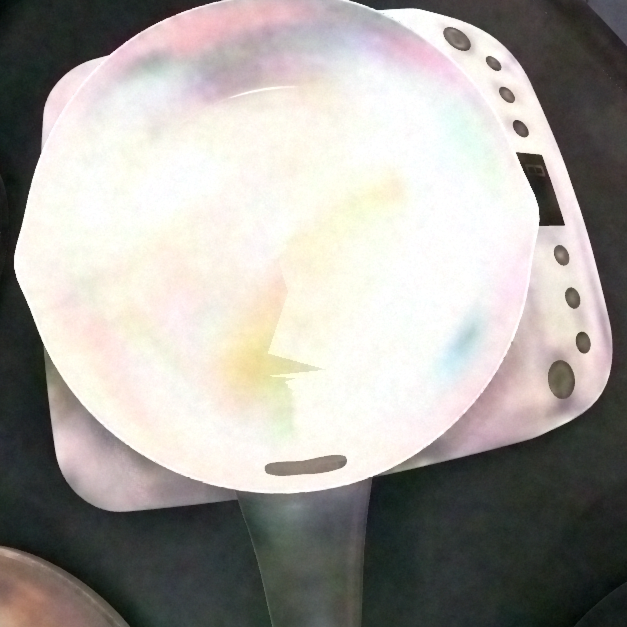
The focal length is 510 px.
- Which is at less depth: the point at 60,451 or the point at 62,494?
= point at 60,451
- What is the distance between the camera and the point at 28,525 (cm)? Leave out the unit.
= 15.7
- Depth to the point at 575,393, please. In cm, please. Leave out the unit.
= 14.1
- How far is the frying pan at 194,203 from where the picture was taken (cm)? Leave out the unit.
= 13.3
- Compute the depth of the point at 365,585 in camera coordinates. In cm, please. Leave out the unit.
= 15.6
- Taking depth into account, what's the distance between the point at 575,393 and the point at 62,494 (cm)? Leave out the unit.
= 17.7
